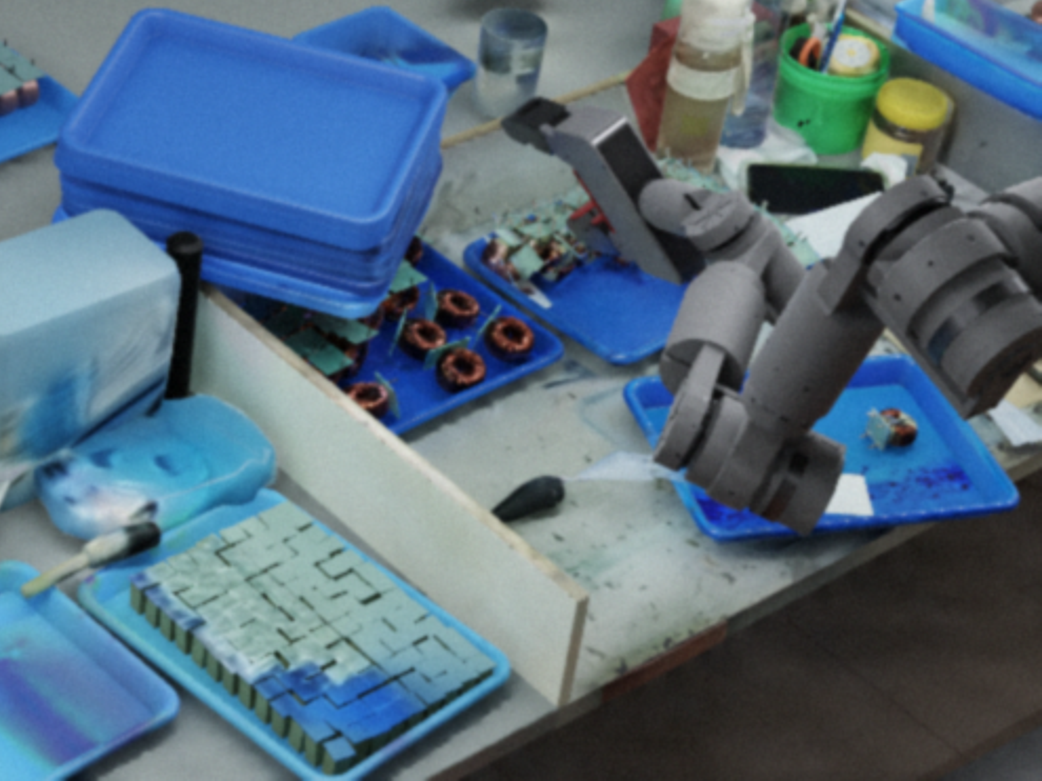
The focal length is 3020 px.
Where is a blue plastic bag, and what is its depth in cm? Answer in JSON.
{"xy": [108, 487], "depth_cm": 277.7}
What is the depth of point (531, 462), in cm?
295.2
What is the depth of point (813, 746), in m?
3.708
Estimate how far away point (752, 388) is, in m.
2.421
